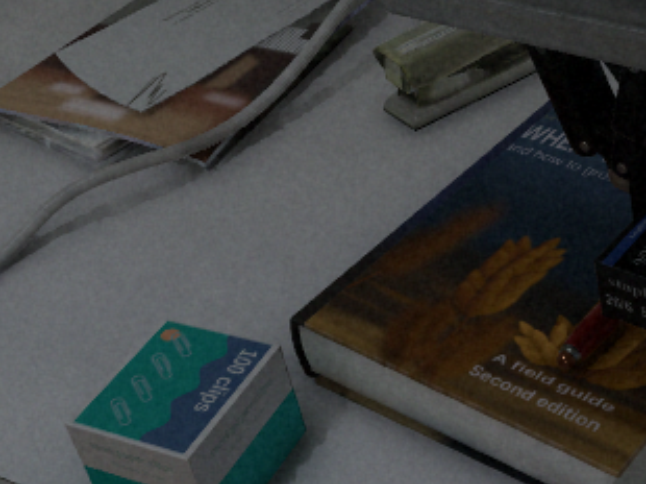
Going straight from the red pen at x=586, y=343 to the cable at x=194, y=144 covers 14.0 inches.
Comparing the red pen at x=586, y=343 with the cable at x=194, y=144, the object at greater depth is the cable.
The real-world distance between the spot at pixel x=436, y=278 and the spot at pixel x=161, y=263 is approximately 8.1 inches.
